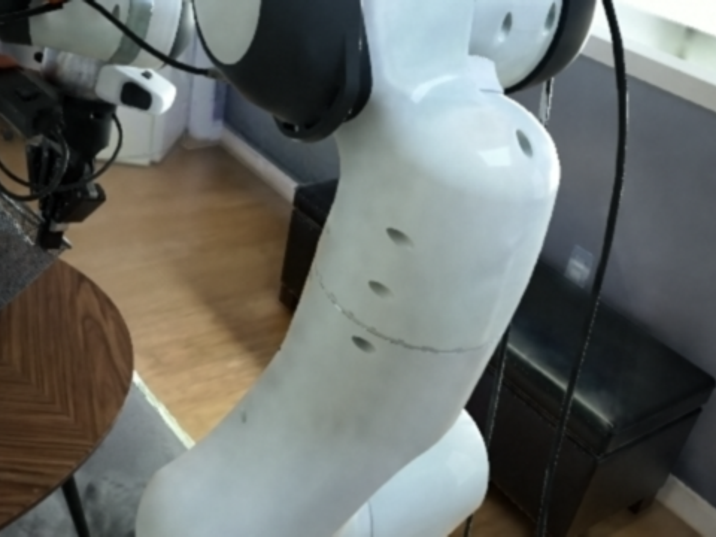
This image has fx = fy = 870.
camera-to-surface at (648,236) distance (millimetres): 2265
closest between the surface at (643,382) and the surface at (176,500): surface at (176,500)
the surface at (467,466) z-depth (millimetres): 593
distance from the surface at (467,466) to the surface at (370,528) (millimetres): 89
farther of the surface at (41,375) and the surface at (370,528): surface at (41,375)
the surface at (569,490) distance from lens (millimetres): 2004
